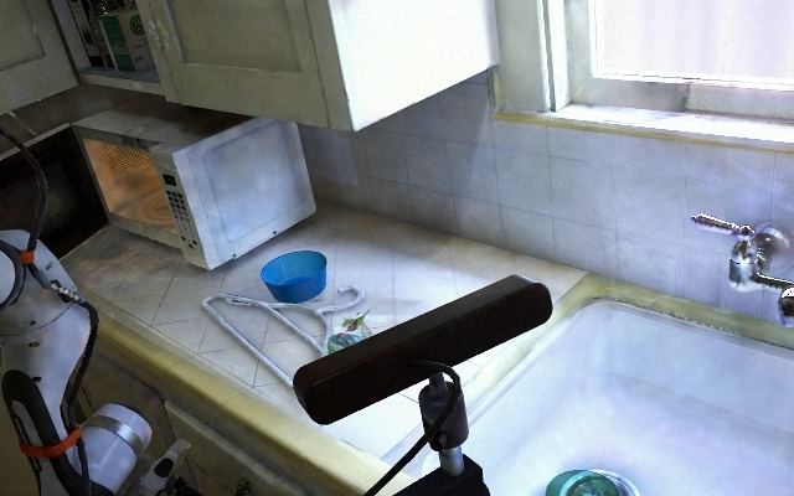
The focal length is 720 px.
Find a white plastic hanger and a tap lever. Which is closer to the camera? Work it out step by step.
White plastic hanger: at (314, 311), depth ≈ 120.6 cm
Tap lever: at (701, 222), depth ≈ 91.7 cm
Depths: 91.7 < 120.6
Closer: tap lever
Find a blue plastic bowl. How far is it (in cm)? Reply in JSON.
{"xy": [298, 279], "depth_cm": 132.5}
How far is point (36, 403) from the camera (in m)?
0.92
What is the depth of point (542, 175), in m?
1.17
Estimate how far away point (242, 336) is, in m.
1.18
